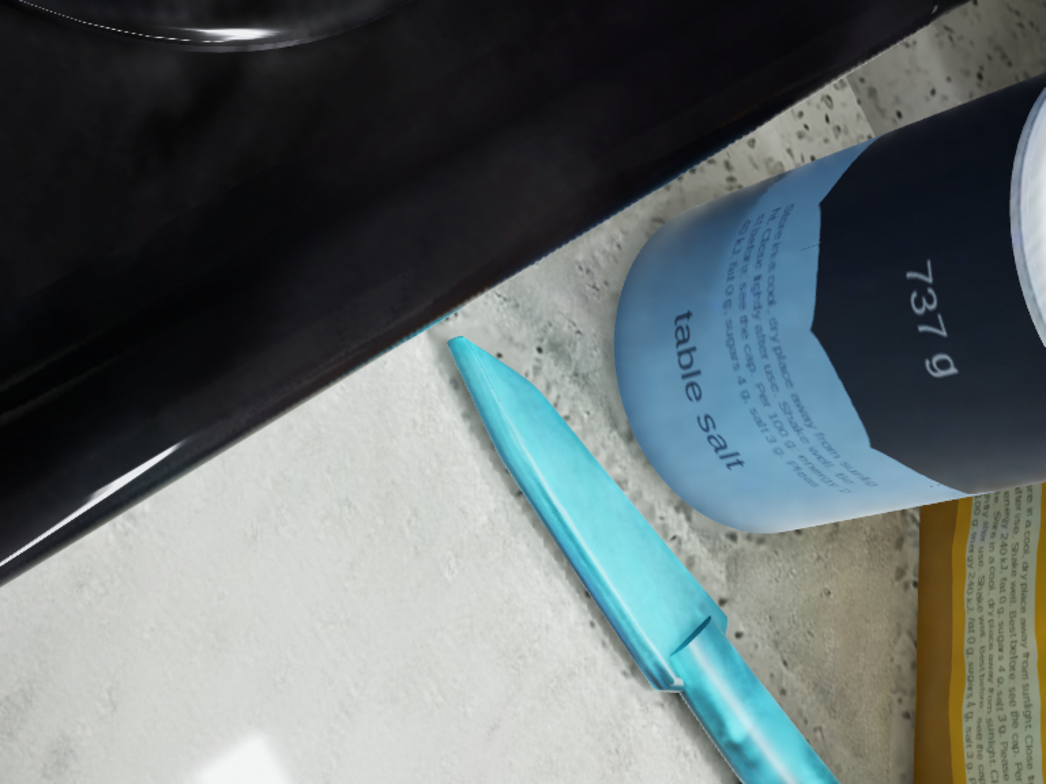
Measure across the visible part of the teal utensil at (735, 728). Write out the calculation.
Physical span ≈ 1.8 cm
Edge pixels: (715, 745), (774, 699)
Span in the image = √((774 − 715)² + (745 − 699)²) = 75 px
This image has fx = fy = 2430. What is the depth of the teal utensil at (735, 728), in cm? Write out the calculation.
Depth = focal length × physical span / span in the image = 2430 × 1.8 / 75 = 58.3 cm
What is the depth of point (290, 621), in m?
0.528
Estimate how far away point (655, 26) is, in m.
0.551
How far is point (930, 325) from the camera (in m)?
0.497
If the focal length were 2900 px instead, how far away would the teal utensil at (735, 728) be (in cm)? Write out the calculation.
Depth = focal length × physical span / span in the image = 2900 × 1.8 / 75 = 69.6 cm
